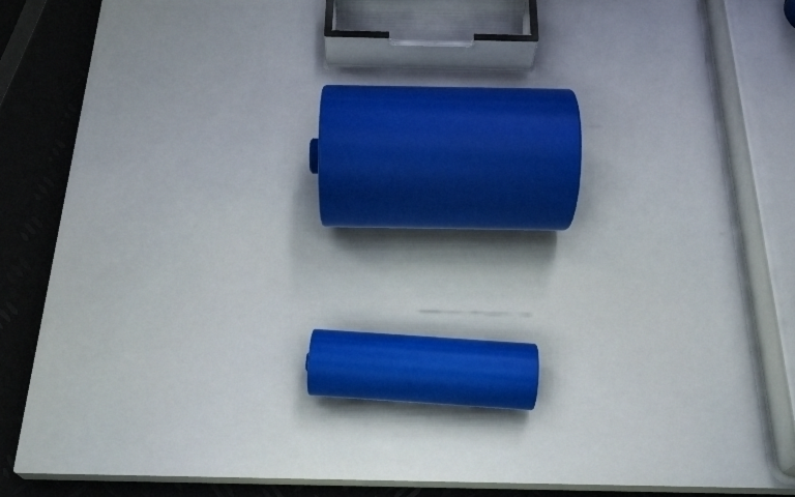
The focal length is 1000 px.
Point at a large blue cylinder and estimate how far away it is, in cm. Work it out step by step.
Position in the image: (442, 174)
Opposite edges: (309, 155), (581, 159)
Size in the image = √((581 − 309)² + (159 − 155)²) = 272 px
Real size ≈ 6.1 cm
Depth = focal length × real size ÷ size in the image = 1000 × 6.1 ÷ 272 = 22.4 cm
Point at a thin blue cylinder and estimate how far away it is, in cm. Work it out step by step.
Position in the image: (328, 358)
Opposite edges: (305, 361), (539, 377)
Size in the image = √((539 − 305)² + (377 − 361)²) = 235 px
Real size ≈ 5.0 cm
Depth = focal length × real size ÷ size in the image = 1000 × 5.0 ÷ 235 = 21.3 cm
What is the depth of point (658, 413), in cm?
22.3
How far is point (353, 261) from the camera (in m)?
0.239
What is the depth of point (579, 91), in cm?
26.2
